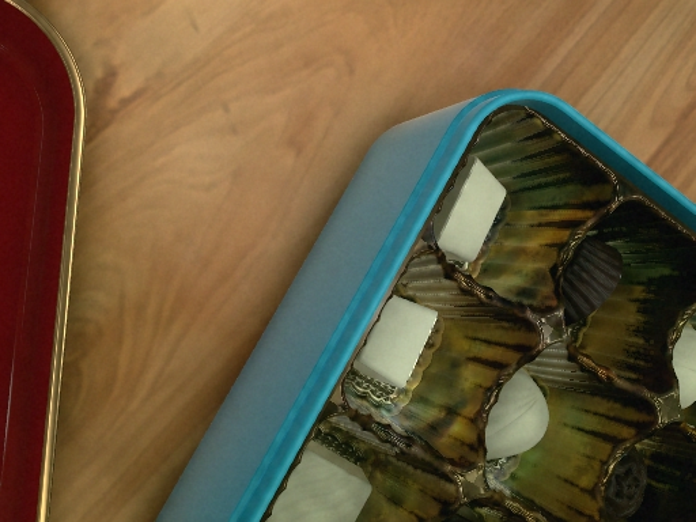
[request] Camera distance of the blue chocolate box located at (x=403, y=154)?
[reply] 21.2 centimeters
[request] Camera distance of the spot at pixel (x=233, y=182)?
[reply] 23.1 centimeters
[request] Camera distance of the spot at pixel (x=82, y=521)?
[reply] 21.8 centimeters
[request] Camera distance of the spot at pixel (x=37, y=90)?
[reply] 20.8 centimeters
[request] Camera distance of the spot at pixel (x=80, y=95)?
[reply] 19.5 centimeters
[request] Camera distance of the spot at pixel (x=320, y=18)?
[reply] 23.9 centimeters
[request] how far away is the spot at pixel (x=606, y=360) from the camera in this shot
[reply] 24.5 centimeters
